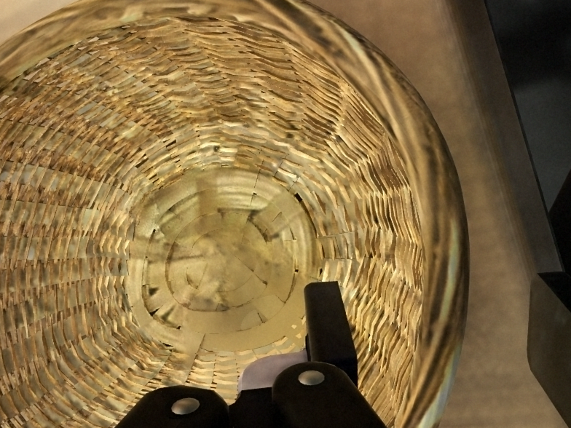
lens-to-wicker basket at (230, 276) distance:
27 cm.
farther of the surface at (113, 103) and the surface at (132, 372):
The surface at (132, 372).
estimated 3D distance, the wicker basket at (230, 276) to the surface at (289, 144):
6 cm.
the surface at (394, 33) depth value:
23 cm.
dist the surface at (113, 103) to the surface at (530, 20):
103 cm.
